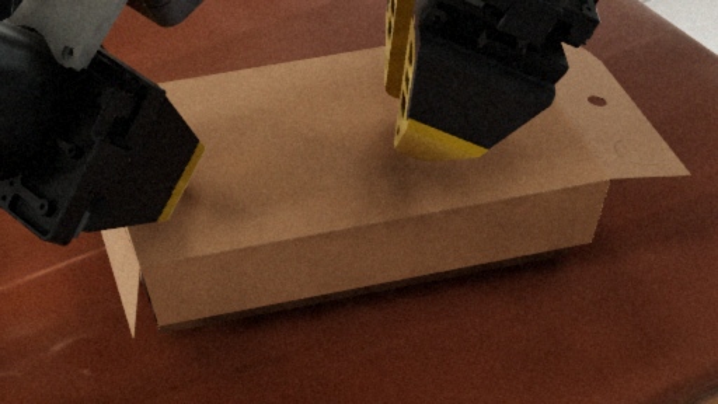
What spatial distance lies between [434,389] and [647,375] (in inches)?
3.37

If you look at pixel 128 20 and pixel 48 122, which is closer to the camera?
pixel 48 122

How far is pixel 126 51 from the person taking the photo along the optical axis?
3.119 ft

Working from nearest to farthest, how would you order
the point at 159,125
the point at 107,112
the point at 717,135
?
the point at 107,112 < the point at 159,125 < the point at 717,135

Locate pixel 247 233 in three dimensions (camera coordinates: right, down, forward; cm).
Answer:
(-4.4, 1.2, 74.9)

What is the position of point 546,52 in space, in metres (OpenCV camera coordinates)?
(0.072, -0.057, 0.735)

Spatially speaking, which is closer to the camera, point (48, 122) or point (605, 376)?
point (48, 122)

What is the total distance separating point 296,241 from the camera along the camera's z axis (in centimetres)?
74.8

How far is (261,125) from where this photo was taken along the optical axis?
81.0cm

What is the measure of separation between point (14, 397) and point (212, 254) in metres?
0.098

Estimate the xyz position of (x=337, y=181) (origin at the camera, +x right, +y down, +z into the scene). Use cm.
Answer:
(-0.9, -0.8, 77.6)

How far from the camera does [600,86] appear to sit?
0.841m

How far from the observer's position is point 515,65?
0.735 meters

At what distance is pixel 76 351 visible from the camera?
30.50 inches

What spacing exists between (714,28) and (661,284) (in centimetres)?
150.4

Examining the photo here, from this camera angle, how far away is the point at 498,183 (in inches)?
30.48

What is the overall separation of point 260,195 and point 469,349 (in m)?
0.105

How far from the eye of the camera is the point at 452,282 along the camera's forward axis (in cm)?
80.8

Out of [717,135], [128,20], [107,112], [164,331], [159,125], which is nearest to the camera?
[107,112]

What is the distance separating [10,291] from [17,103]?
0.518ft

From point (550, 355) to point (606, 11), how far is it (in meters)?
0.265

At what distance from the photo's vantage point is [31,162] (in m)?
0.685

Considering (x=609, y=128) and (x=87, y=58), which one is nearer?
(x=87, y=58)
